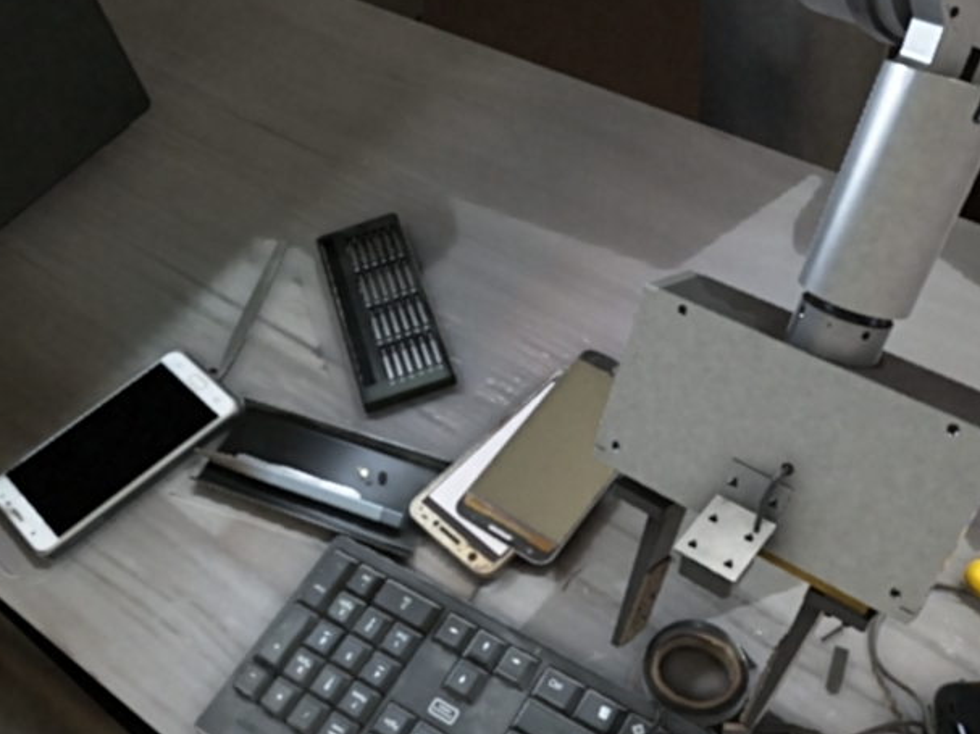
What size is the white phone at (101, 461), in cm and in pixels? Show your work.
Actual size ≈ 15.3 cm
Edge pixels: (16, 527), (214, 375)
Size in the image = √((214 − 16)² + (527 − 375)²) = 250 px
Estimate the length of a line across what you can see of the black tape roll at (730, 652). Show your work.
Actual size ≈ 5.4 cm
Edge pixels: (647, 644), (745, 697)
Size in the image = √((745 − 647)² + (697 − 644)²) = 111 px
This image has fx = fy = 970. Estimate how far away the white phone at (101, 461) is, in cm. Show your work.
Depth = focal length × actual size / size in the image = 970 × 15.3 / 250 = 59.4 cm
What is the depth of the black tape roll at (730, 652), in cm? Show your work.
Depth = focal length × actual size / size in the image = 970 × 5.4 / 111 = 47.2 cm
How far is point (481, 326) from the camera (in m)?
0.641
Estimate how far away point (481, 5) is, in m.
2.078
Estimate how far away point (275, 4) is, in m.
0.875
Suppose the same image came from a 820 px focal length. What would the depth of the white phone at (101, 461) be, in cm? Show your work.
Depth = focal length × actual size / size in the image = 820 × 15.3 / 250 = 50.2 cm
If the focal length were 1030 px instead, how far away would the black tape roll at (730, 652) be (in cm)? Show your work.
Depth = focal length × actual size / size in the image = 1030 × 5.4 / 111 = 50.1 cm
